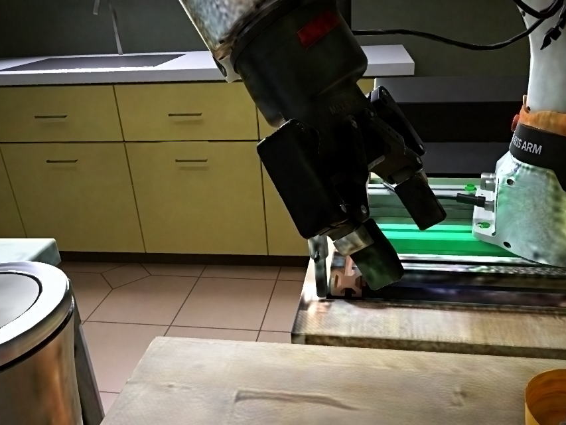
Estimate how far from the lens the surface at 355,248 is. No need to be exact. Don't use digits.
Twenty-seven centimetres.
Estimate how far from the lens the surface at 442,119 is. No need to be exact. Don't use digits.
One hundred nine centimetres.
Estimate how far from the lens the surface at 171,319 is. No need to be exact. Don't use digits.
Two hundred centimetres.
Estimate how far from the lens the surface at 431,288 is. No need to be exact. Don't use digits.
Fifty-five centimetres.
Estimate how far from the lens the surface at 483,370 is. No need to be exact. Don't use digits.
Thirty-nine centimetres.
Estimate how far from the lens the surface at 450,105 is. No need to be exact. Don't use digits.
One hundred eight centimetres.
